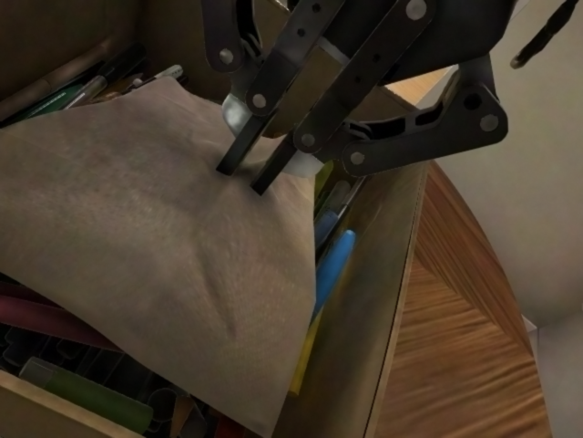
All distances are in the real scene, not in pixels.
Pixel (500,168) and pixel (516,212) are 20.1 cm apart.
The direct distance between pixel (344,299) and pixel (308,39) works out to 13.9 cm.
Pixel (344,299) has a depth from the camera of 24.0 cm.
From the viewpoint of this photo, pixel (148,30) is 29.7 cm away.
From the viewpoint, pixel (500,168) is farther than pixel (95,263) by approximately 152.1 cm.
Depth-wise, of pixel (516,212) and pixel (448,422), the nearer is pixel (448,422).
